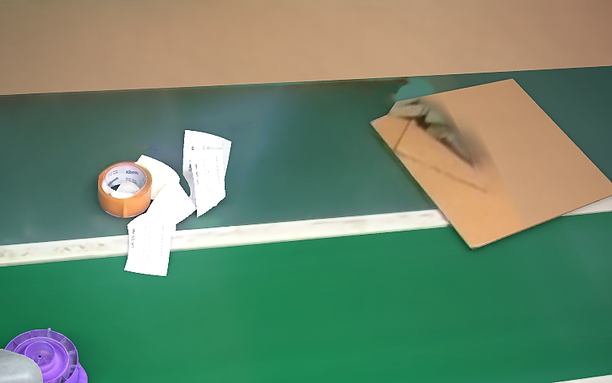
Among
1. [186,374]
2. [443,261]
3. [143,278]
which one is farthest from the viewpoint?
[443,261]

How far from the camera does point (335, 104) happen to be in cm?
257.6

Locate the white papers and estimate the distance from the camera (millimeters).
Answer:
(175, 203), 2276 millimeters

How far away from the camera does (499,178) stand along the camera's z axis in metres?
2.483

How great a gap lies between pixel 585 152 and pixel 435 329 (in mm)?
661

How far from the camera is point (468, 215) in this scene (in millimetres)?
2391

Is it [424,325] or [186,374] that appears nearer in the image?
[186,374]

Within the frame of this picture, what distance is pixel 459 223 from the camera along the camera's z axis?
2371 mm

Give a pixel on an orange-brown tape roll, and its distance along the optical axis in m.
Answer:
[127, 208], 2.232 m

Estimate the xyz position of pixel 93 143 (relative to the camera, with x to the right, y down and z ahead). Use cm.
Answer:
(-43.5, -9.9, 237.7)

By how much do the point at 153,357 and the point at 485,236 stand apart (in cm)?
73.6

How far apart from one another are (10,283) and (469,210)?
0.933 m

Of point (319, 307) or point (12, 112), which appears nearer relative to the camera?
point (319, 307)

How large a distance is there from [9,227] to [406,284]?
766 millimetres

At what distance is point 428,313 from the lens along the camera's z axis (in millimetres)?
2206

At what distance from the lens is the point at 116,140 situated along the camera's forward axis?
239.2 cm

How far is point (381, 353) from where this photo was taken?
2.122 m

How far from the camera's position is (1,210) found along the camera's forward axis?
7.265 ft

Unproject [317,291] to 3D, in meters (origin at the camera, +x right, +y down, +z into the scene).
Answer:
(0.022, 0.190, 2.201)
